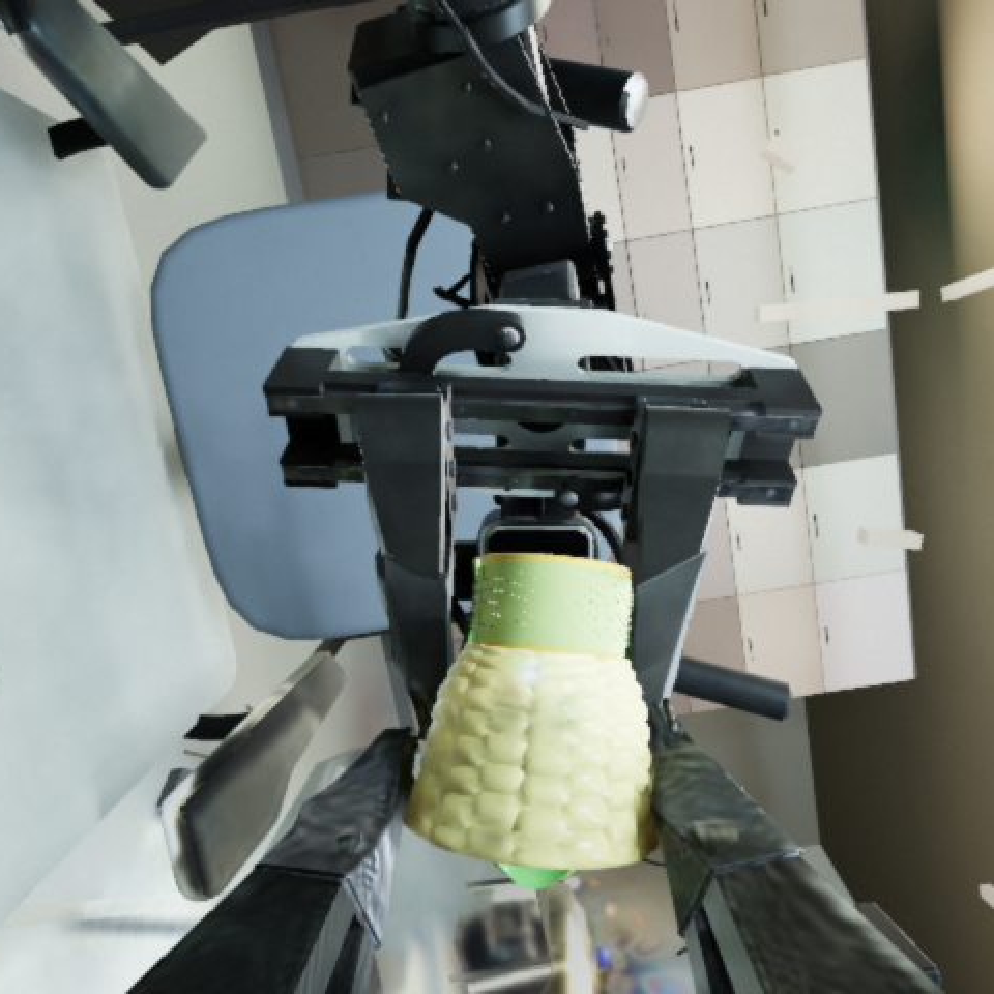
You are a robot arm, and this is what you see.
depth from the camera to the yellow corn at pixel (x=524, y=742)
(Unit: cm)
9.5 cm
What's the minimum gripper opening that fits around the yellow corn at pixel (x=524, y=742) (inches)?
1.2 in
